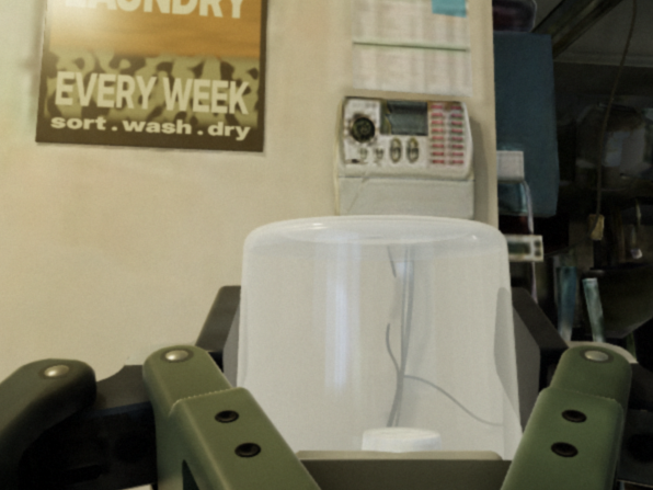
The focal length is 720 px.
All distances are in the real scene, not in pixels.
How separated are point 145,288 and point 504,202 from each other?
640 mm

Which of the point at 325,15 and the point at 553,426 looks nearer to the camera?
the point at 553,426

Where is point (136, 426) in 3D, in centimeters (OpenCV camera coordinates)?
(-3.2, 3.0, 12.3)

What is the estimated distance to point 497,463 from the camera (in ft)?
0.333

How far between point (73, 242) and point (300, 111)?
335 millimetres

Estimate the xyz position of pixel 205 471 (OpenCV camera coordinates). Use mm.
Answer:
(-15, 28, 91)

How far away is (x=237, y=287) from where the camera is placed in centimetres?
16.7

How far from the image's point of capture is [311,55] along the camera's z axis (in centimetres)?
97.4

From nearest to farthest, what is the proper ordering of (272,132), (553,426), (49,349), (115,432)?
(553,426) → (115,432) → (49,349) → (272,132)

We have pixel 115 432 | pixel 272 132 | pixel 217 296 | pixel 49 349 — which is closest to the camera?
pixel 115 432

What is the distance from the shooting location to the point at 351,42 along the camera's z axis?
984 millimetres

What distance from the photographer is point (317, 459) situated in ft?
0.336

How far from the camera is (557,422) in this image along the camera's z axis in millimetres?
99

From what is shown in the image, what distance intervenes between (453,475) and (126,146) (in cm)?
88.5

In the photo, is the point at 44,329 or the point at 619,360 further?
the point at 44,329

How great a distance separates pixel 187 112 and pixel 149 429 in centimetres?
85.1

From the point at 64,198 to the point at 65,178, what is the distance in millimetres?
27

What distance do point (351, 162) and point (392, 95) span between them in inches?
4.99

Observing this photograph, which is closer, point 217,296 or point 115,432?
point 115,432

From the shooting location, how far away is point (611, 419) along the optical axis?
100mm

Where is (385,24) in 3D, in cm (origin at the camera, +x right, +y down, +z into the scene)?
(8.2, -30.7, 99.2)

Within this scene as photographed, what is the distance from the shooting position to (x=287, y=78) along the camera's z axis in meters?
0.966

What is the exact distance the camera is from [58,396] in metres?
0.115
